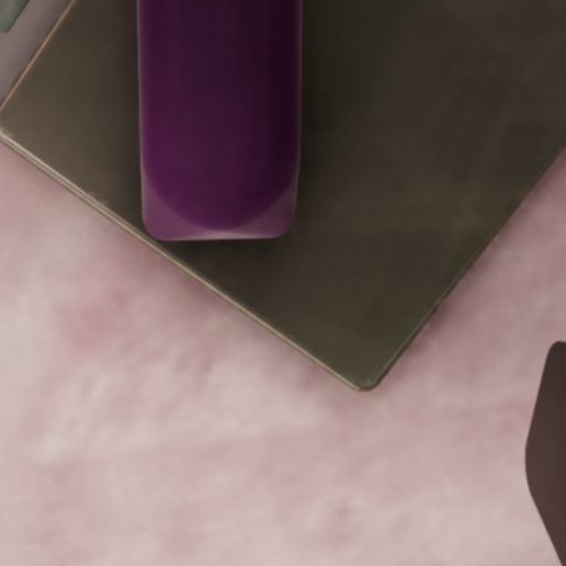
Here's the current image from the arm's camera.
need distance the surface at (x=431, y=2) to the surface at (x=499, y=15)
1.3 cm
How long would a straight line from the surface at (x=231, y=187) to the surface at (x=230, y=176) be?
0.2 cm
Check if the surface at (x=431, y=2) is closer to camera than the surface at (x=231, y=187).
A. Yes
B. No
B
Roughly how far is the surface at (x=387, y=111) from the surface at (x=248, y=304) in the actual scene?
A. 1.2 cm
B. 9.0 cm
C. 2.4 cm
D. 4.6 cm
D
